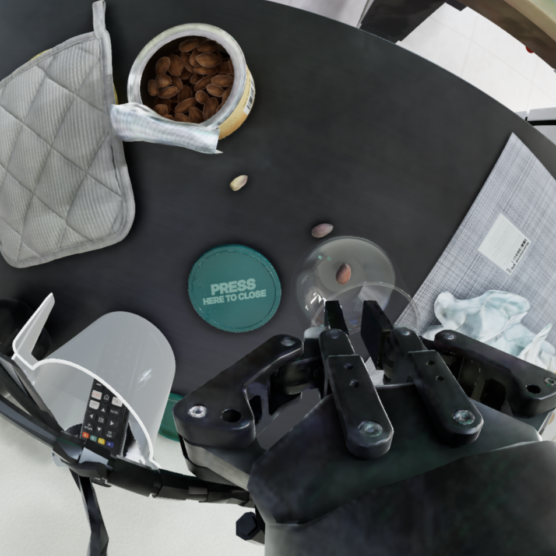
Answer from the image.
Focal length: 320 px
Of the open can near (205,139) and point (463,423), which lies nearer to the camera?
point (463,423)
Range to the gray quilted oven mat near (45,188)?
24.3 centimeters
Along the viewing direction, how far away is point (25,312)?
29.2 centimeters
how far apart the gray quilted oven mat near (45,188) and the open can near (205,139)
19.1 centimeters
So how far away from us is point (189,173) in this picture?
25.8 centimeters
